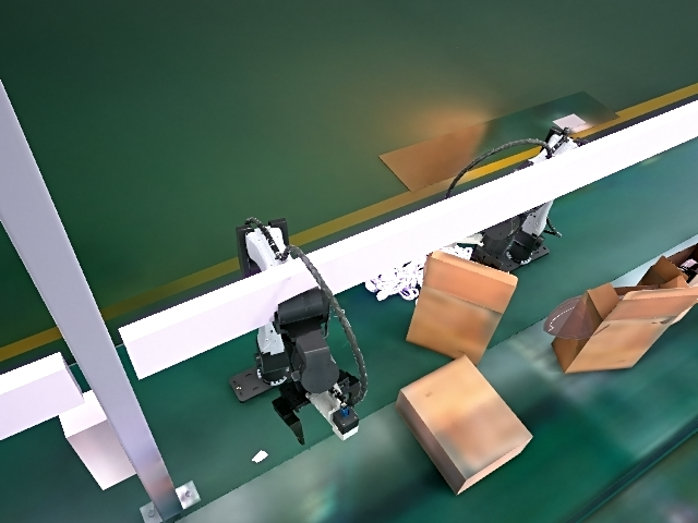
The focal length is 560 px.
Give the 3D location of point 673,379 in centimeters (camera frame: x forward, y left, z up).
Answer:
(144.4, -83.0, -30.3)

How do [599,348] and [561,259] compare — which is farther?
[561,259]

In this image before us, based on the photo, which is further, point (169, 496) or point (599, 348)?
point (599, 348)

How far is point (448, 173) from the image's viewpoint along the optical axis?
10.113 feet

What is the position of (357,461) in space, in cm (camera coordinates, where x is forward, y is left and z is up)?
(123.6, -1.8, -43.8)

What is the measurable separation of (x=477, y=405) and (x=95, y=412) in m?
0.785

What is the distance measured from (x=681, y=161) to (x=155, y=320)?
6.643ft

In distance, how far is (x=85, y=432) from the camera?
0.813 metres

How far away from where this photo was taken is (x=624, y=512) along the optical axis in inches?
47.52

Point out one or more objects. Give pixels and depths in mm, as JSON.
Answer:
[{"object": "clear bag", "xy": [573, 325], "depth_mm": 1323}, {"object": "metal post", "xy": [36, 223], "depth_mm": 501}, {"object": "closed brown box", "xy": [468, 446], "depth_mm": 1185}]

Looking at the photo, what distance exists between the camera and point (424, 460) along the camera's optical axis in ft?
4.102

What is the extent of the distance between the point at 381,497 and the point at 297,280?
62.5 cm

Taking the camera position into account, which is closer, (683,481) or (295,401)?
(295,401)

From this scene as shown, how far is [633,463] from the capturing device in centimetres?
128.6

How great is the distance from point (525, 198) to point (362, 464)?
26.10 inches

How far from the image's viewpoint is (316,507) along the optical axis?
3.826 ft

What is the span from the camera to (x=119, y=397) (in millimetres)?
749

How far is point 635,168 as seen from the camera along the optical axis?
79.03 inches
